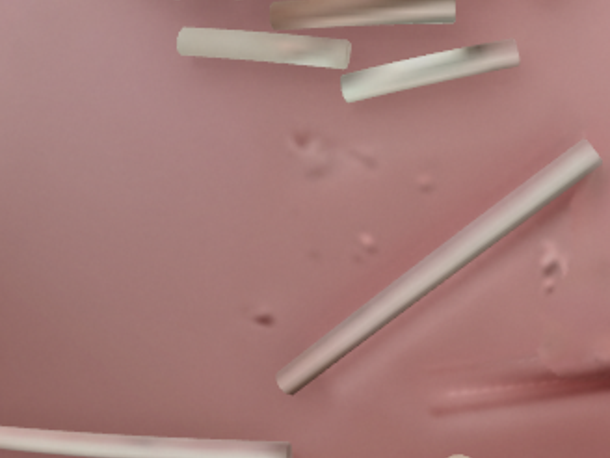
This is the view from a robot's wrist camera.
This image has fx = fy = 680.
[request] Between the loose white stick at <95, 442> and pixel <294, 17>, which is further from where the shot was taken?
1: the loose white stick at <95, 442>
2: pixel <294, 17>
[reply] 1: the loose white stick at <95, 442>
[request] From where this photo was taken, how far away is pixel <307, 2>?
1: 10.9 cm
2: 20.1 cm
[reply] 1: 10.9 cm
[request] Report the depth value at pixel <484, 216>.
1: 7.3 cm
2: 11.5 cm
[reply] 2: 11.5 cm
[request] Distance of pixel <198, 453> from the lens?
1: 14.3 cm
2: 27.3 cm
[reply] 1: 14.3 cm
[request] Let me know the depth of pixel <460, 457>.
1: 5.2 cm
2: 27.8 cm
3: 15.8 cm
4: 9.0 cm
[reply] 4: 9.0 cm
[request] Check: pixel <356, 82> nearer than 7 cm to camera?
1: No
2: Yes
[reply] 1: No
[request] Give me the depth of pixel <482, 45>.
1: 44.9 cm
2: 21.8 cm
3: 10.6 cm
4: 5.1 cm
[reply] 3: 10.6 cm
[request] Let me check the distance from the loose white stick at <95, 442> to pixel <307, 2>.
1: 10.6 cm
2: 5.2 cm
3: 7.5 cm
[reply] 1: 10.6 cm
